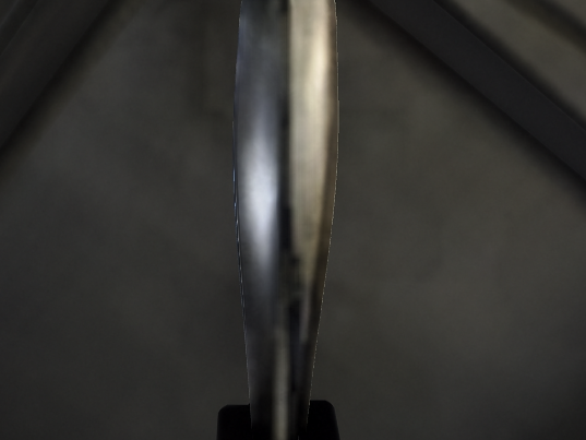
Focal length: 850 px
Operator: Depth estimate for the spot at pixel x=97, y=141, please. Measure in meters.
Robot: 0.19 meters
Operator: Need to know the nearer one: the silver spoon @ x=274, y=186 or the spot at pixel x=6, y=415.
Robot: the silver spoon @ x=274, y=186
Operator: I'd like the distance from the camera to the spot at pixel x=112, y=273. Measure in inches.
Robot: 8 inches
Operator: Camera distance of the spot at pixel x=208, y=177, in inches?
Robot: 8 inches
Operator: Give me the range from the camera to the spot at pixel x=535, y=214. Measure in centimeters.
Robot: 21 centimeters
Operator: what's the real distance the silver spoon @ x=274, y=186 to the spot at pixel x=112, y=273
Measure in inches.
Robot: 4 inches
